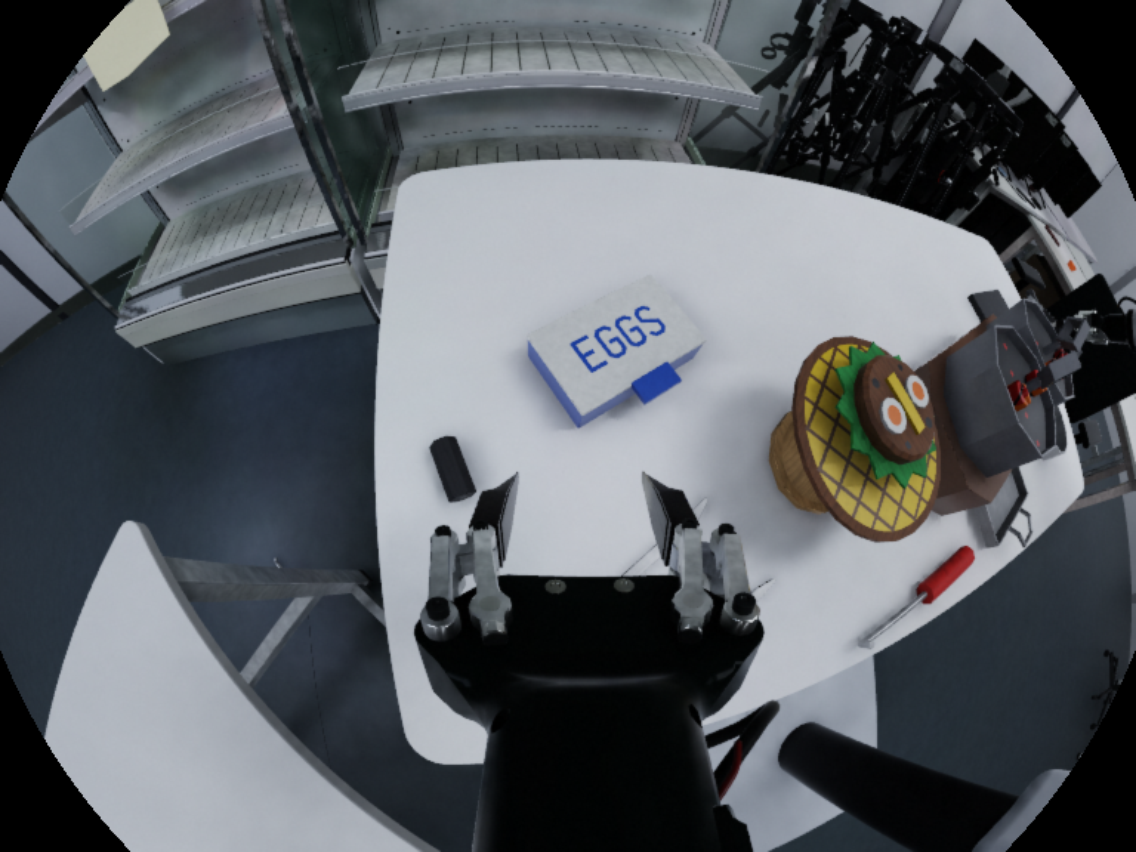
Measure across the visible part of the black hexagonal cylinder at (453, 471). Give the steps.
Actual size ≈ 4.9 cm
Opposite edges: (440, 438), (464, 499)
Apparent size = sqrt((464 - 440)^2 + (499 - 438)^2) = 66 px
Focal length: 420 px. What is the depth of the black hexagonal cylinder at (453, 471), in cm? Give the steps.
Depth = focal length * actual size / apparent size = 420 * 4.9 / 66 = 31.2 cm
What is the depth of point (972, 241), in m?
0.531
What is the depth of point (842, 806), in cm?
39.0
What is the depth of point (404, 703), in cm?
25.1
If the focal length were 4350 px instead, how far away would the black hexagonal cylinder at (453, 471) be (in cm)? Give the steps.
Depth = focal length * actual size / apparent size = 4350 * 4.9 / 66 = 323.0 cm
